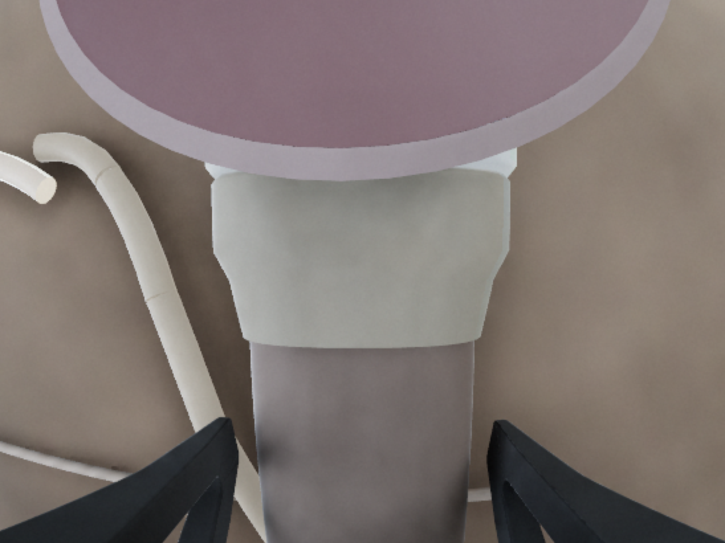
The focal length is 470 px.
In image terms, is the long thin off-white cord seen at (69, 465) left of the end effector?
yes

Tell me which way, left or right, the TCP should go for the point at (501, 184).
right

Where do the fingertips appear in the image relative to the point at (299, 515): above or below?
above

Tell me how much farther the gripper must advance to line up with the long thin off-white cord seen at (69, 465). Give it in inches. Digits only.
0.3

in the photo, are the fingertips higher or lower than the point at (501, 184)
lower

